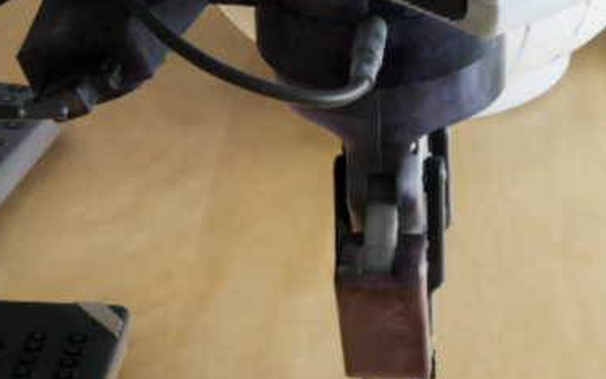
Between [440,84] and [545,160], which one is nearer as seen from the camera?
[440,84]

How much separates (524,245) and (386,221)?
0.693 ft

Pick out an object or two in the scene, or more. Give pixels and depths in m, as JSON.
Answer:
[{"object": "large black remote", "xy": [26, 370], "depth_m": 0.928}]

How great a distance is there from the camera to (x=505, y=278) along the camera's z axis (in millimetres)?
1017

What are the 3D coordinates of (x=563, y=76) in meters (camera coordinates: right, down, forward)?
(0.111, -0.048, 1.154)

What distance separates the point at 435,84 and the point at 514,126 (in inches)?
11.68

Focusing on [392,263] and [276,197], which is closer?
[392,263]

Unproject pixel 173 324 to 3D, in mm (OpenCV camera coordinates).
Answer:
(-48, 50, 1001)

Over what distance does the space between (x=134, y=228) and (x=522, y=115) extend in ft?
0.576

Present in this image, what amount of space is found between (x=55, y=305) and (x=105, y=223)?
110 millimetres

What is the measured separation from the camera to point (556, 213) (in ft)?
3.464

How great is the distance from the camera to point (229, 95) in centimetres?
115.4

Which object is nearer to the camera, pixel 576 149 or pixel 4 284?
pixel 4 284

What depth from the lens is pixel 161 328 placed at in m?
1.000

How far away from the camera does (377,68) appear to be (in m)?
0.789

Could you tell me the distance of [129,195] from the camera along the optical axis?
108.5 cm

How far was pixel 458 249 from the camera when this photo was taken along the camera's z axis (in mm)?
1037

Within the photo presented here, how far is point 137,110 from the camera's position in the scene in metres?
1.148
